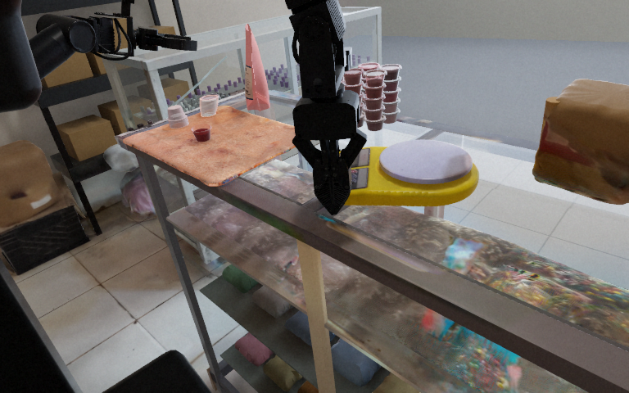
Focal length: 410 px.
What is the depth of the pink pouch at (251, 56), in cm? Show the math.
True size ≈ 21.9 cm
Edges: (246, 23), (259, 110)
Size in the image = √((259 - 246)² + (110 - 23)²) = 88 px
Distance from the camera = focal length · true size / size in the image = 410 · 21.9 / 88 = 102.0 cm
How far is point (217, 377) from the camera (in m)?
1.425
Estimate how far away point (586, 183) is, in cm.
56.3
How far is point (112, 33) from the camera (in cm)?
107.7
